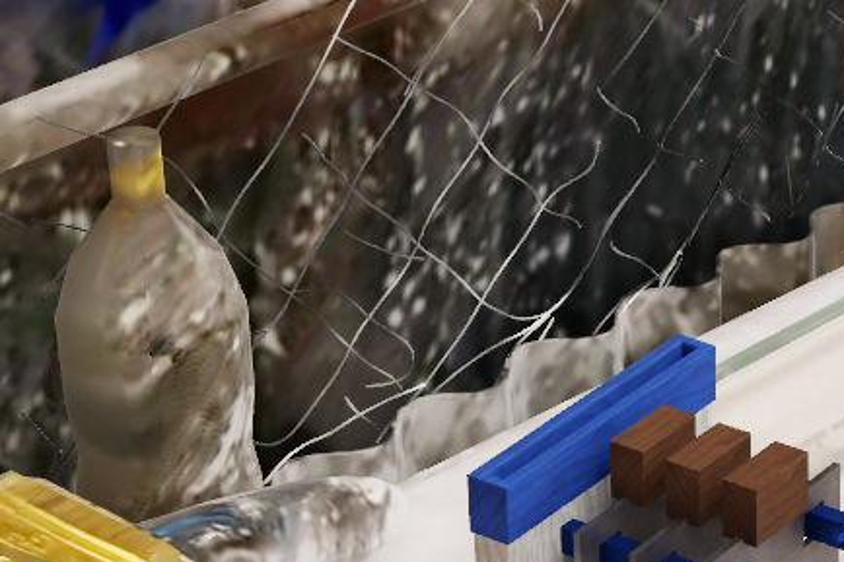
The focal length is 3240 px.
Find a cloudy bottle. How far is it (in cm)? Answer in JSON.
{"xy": [170, 384], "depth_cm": 134.9}
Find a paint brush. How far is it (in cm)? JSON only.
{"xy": [45, 555], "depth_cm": 123.2}
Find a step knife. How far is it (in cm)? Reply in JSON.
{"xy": [767, 527], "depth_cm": 116.3}
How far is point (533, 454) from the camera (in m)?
1.184
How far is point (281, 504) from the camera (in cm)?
135.3
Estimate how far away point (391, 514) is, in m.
1.398
